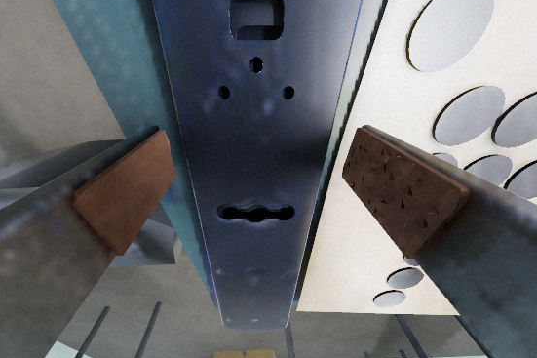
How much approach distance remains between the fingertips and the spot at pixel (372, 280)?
0.014 m.
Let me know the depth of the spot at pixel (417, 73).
0.088 m.
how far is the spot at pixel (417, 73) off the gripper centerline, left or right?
Right by 0.077 m.
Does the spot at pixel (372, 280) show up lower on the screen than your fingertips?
Yes.
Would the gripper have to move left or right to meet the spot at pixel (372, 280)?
Right.
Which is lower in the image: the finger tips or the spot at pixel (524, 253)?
The spot at pixel (524, 253).
